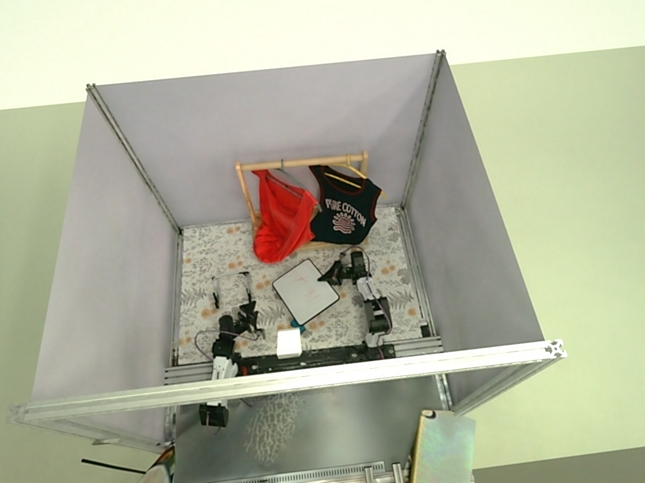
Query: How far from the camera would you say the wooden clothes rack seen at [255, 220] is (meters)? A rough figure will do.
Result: approximately 2.2 metres
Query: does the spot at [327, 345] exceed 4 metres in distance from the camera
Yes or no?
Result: no
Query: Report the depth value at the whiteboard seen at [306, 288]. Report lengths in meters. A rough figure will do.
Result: approximately 2.0 metres
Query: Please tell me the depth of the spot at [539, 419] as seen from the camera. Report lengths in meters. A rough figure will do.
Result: approximately 2.6 metres
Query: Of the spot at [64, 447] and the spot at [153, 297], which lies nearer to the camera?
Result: the spot at [153, 297]
